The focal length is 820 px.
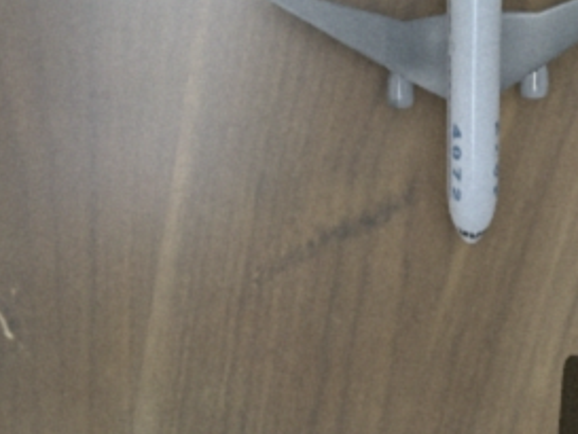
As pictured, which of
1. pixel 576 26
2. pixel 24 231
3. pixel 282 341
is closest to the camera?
pixel 576 26

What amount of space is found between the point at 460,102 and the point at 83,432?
0.633 ft

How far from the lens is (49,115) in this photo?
0.912 ft

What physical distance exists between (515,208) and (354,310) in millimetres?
70

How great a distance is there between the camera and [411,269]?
30.7cm

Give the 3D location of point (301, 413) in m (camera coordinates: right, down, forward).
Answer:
(0.005, 0.077, 0.329)

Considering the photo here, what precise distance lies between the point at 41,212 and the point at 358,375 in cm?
13.5

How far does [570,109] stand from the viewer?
0.936ft

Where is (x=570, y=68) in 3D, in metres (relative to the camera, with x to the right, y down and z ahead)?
(0.096, -0.051, 0.280)

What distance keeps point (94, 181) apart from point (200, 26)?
6.7 centimetres

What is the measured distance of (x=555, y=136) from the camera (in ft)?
0.948

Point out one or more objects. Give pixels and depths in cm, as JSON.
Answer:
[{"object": "toy aeroplane", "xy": [416, 51], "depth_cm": 26.2}]

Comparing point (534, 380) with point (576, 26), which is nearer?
point (576, 26)

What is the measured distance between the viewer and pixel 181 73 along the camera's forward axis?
27.4 cm

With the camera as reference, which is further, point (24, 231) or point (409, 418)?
point (409, 418)

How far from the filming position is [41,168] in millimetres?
285

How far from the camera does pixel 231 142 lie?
11.21 inches

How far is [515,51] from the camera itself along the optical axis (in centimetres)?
26.3
